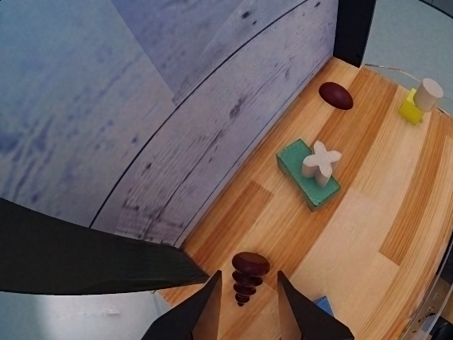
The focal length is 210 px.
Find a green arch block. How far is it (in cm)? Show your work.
Position in the image: (299, 149)
Edge pixels: (286, 146), (328, 202)
Apparent size = sqrt((328 - 286)**2 + (202 - 146)**2) = 70 px
Actual size ~ 6.3 cm
Depth = focal length * actual size / apparent size = 210 * 6.3 / 70 = 18.9 cm
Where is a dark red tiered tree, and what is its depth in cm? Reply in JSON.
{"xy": [246, 276], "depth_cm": 16.5}
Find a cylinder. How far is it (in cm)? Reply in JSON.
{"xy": [425, 91], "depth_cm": 16.3}
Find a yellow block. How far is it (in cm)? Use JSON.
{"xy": [410, 110], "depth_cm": 20.0}
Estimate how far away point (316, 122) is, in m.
0.233
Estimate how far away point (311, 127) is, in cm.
23.2
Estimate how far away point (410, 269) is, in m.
0.163
